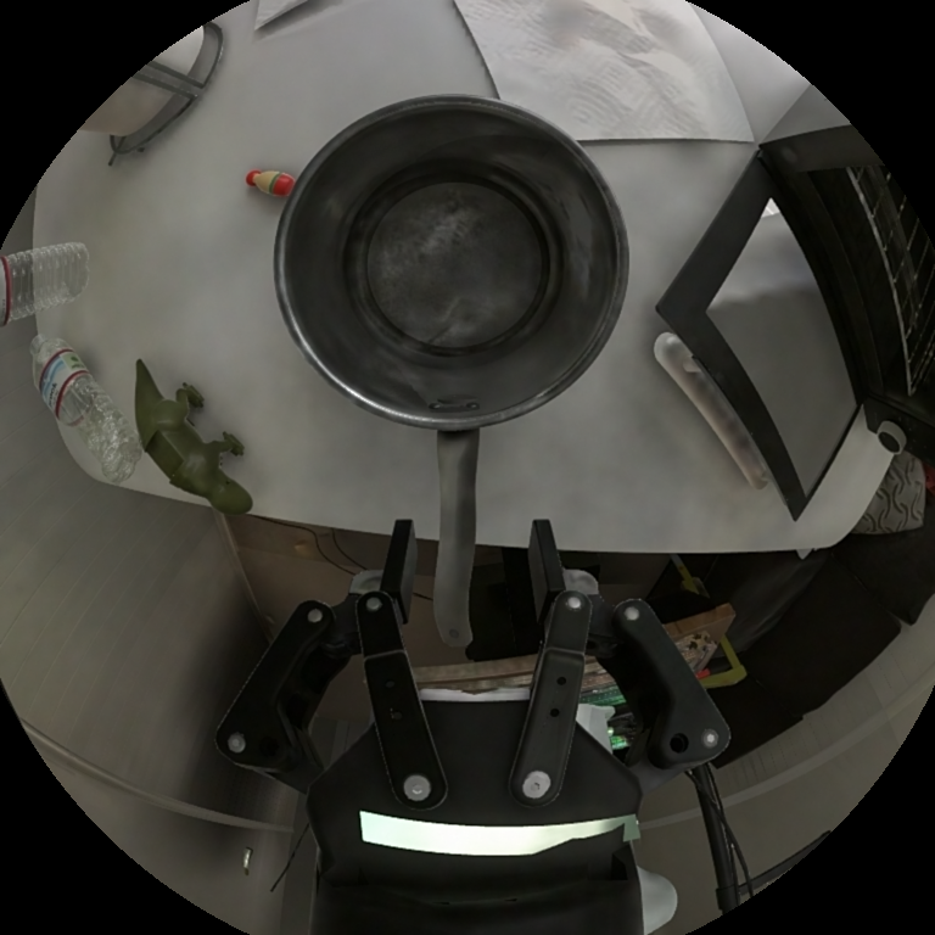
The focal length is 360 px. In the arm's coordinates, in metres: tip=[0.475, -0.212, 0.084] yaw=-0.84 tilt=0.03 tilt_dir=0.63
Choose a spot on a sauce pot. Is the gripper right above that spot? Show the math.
Sauce pot: at (470, 208)
Where the gripper would land: (471, 484)
Error right in the picture ~ -0.001 m
Error up in the picture ~ 0.144 m
Picture right, in the arm's axes = (cos(yaw), sin(yaw)) = (cos(-0.84), sin(-0.84)) = (0.667, -0.745)
Picture up, in the arm's axes = (-sin(yaw), cos(yaw)) = (0.745, 0.667)
Move = error right * picture right + error up * picture up = -0.001 * (0.667, -0.745) + 0.144 * (0.745, 0.667) = (0.107, 0.097) m
Target = tip + move = (0.475, -0.212) + (0.107, 0.097) = (0.582, -0.115) m
Length of the move = sqrt(0.107**2 + 0.097**2) = 0.144 m
Lined up (within 0.02 m)? 0.144 >= 0.02, so no
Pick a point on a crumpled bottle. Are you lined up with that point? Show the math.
Crumpled bottle: at (76, 401)
Where the gripper would land: (471, 484)
Error right in the picture ~ -0.368 m
Error up in the picture ~ 0.060 m
Picture right, in the arm's axes = (cos(yaw), sin(yaw)) = (cos(-0.84), sin(-0.84)) = (0.667, -0.745)
Picture up, in the arm's axes = (-sin(yaw), cos(yaw)) = (0.745, 0.667)
Move = error right * picture right + error up * picture up = -0.368 * (0.667, -0.745) + 0.060 * (0.745, 0.667) = (-0.201, 0.314) m
Target = tip + move = (0.475, -0.212) + (-0.201, 0.314) = (0.274, 0.102) m
Length of the move = sqrt((-0.201)**2 + 0.314**2) = 0.373 m
Lined up (within 0.02 m)? 0.373 >= 0.02, so no
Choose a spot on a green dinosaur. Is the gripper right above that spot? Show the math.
Green dinosaur: at (188, 466)
Where the gripper would land: (471, 484)
Error right in the picture ~ -0.207 m
Error up in the picture ~ -0.005 m, after correcting for the viewing angle (in raw pixels, the point is above the landing spot)
Picture right, in the arm's axes = (cos(yaw), sin(yaw)) = (cos(-0.84), sin(-0.84)) = (0.667, -0.745)
Picture up, in the arm's axes = (-sin(yaw), cos(yaw)) = (0.745, 0.667)
Move = error right * picture right + error up * picture up = -0.207 * (0.667, -0.745) + (-0.005) * (0.745, 0.667) = (-0.142, 0.151) m
Target = tip + move = (0.475, -0.212) + (-0.142, 0.151) = (0.333, -0.061) m
Length of the move = sqrt((-0.142)**2 + 0.151**2) = 0.207 m
Lined up (within 0.02 m)? 0.207 >= 0.02, so no
